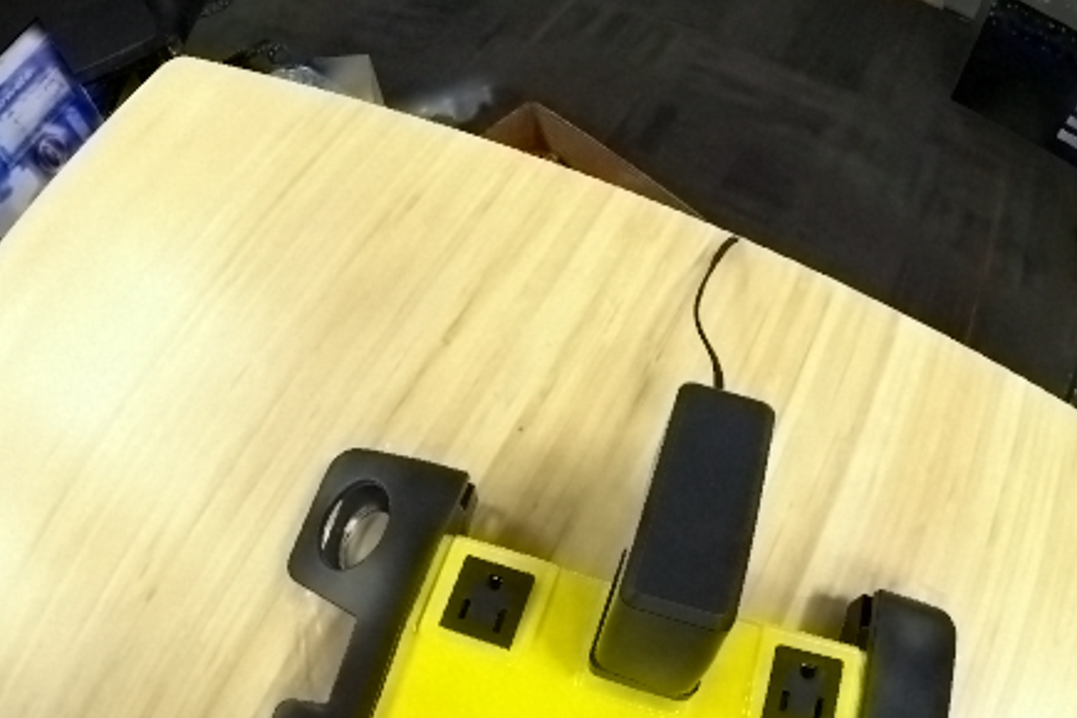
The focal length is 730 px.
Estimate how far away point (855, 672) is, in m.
0.229
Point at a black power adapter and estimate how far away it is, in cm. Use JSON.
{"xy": [724, 464], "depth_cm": 19.2}
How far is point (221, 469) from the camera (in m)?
0.314
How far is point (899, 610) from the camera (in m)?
0.238
